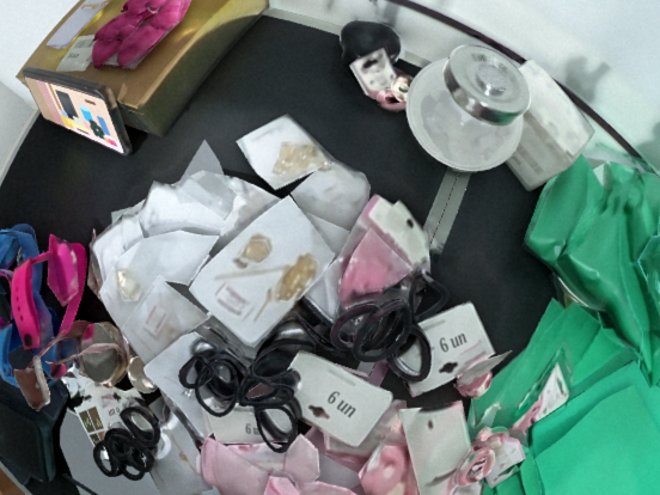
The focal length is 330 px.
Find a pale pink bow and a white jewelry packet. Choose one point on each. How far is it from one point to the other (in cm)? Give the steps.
Pale pink bow: pixel (316, 488), depth ≈ 17.8 cm
White jewelry packet: pixel (268, 257), depth ≈ 20.1 cm
Offset across the image ≈ 14.8 cm
Depth offset = 20.1 - 17.8 = 2.3 cm
Distance = √(offset across the image² + depth offset²) = √(14.8² + 2.3²) = 15.0 cm
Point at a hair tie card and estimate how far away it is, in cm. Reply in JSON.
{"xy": [355, 415], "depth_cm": 18.3}
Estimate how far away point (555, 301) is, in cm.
22.8
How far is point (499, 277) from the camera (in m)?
0.231
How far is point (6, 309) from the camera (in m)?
0.216
